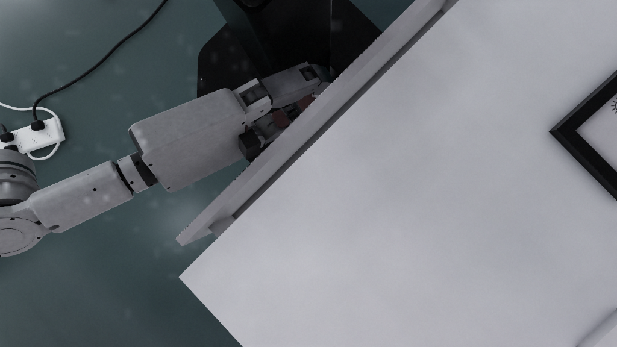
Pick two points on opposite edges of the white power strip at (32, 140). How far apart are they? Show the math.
True span ≈ 9.0 cm
Edges: (27, 126), (35, 149)
Span in the image = √((35 − 27)² + (149 − 126)²) = 24 px
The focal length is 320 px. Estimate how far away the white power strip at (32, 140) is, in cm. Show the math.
Distance from the camera = focal length × true span / span in the image = 320 × 9.0 / 24 = 120.0 cm
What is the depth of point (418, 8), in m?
0.416
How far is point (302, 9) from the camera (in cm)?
44.1
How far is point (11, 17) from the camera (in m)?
1.231
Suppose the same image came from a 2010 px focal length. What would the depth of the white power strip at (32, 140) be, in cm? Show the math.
Distance from the camera = focal length × true span / span in the image = 2010 × 9.0 / 24 = 753.8 cm
